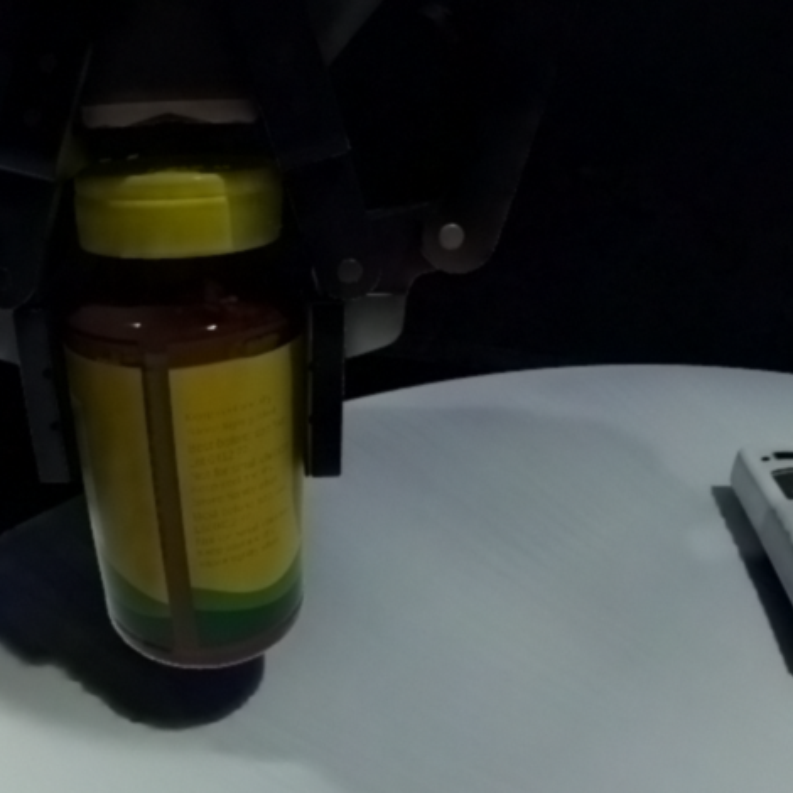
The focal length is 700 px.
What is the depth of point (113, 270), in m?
0.12
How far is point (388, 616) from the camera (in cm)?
21.5
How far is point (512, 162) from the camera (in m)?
0.12
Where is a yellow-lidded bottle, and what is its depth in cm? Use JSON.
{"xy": [161, 517], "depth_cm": 13.0}
